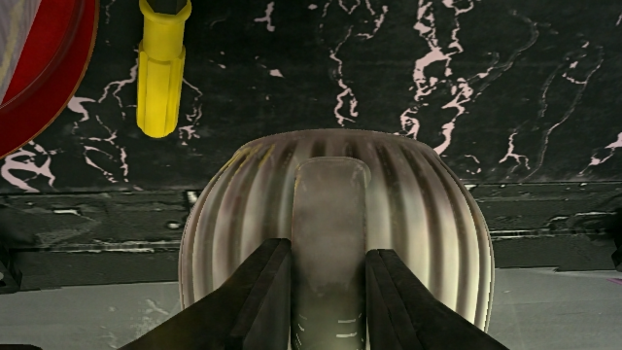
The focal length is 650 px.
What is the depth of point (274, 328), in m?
0.12
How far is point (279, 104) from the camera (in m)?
0.33
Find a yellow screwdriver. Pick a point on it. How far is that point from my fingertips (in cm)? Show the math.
Where the fingertips would meet: pixel (328, 238), depth ≈ 14.5 cm
Yellow screwdriver: pixel (169, 67), depth ≈ 27.4 cm
Ahead = object depth − fingertip depth = 27.4 − 14.5 = 12.9 cm
Right of the fingertips ≈ -6.4 cm
Down from the fingertips ≈ -6.0 cm
Distance = √(ahead² + right² + down²) = √(12.9² + (-6.4)² + (-6.0)²) = 15.6 cm
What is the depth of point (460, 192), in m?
0.19
